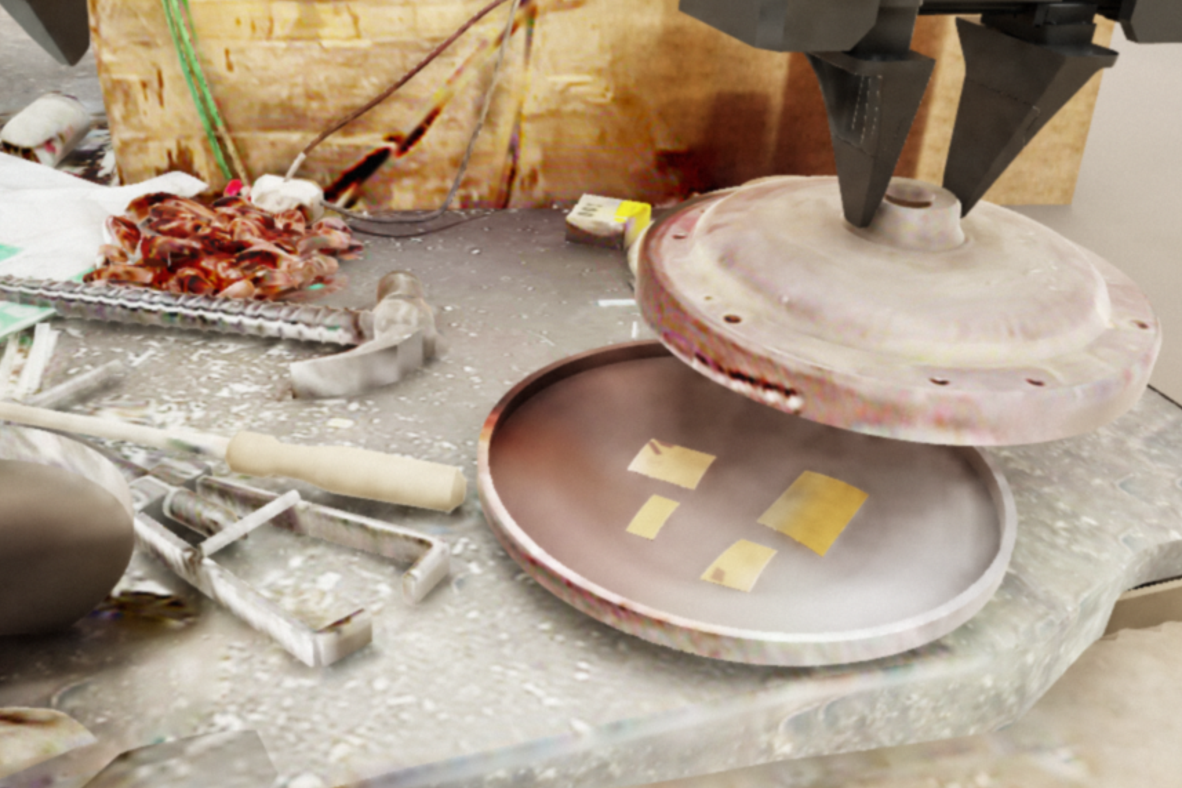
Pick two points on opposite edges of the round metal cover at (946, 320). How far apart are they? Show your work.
Real span ≈ 19.0 cm
Opposite edges: (640, 244), (1151, 372)
Span in the image = sqrt((1151 - 640)^2 + (372 - 244)^2) = 527 px
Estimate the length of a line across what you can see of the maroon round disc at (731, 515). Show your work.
Real span ≈ 19.6 cm
Opposite edges: (481, 433), (988, 600)
Span in the image = sqrt((988 - 481)^2 + (600 - 433)^2) = 534 px
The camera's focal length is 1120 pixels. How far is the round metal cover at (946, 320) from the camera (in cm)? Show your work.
Distance = focal length * real span / span in the image = 1120 * 19.0 / 527 = 40.4 cm
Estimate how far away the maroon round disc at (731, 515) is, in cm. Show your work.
Distance = focal length * real span / span in the image = 1120 * 19.6 / 534 = 41.1 cm
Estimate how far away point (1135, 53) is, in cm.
130.6
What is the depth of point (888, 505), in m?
0.44
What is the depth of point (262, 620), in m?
0.35
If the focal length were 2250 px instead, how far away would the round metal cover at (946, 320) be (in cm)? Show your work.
Distance = focal length * real span / span in the image = 2250 * 19.0 / 527 = 81.1 cm
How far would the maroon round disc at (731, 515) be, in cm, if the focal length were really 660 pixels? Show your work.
Distance = focal length * real span / span in the image = 660 * 19.6 / 534 = 24.2 cm
